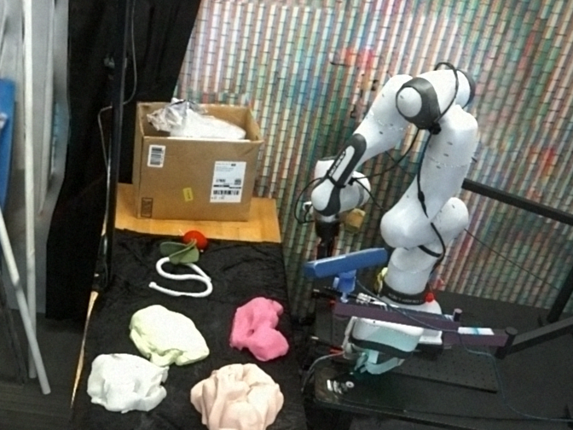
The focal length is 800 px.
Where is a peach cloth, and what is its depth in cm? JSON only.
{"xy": [235, 392], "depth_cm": 197.4}
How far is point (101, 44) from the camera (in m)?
2.698
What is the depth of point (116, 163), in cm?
213.3
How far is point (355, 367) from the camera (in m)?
2.170
